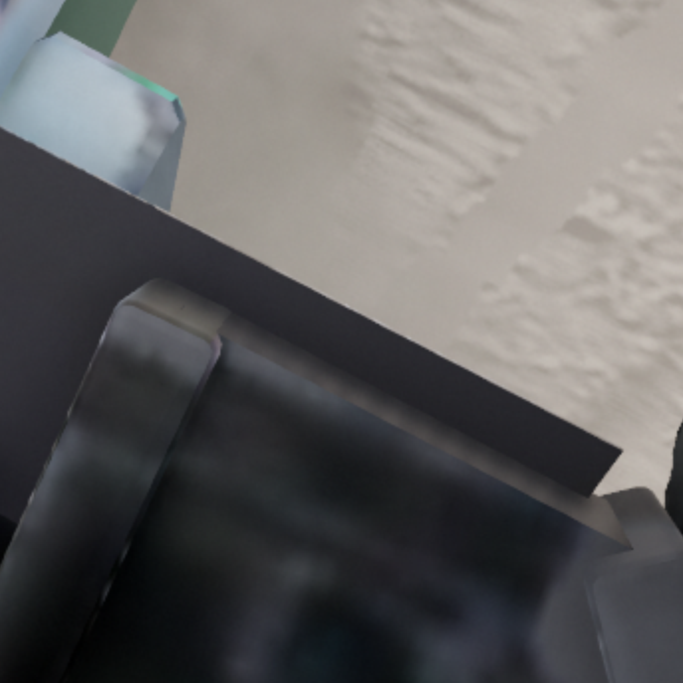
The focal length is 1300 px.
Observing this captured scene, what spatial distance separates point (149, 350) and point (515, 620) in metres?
0.03

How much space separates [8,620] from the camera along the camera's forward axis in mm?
94

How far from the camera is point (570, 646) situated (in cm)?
9.6

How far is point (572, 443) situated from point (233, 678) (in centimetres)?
3.2

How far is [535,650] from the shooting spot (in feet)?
0.31

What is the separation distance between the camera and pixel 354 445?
0.307 ft

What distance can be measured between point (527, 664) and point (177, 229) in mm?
42

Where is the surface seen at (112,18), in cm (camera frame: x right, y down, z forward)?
(-2.9, -4.1, 16.7)

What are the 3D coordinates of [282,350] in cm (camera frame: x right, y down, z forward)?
(-0.4, 0.1, 9.8)

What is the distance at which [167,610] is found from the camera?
9.6 centimetres

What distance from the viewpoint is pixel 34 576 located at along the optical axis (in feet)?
0.31

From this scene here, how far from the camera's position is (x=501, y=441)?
0.336 feet

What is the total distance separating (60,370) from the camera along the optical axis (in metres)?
0.10

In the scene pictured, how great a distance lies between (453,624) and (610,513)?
1.6 centimetres

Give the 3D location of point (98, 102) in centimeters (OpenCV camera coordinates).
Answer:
(-2.3, -2.3, 12.2)

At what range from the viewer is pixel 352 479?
9.4 centimetres

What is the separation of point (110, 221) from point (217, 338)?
0.02 m

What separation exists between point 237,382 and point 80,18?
0.253 ft
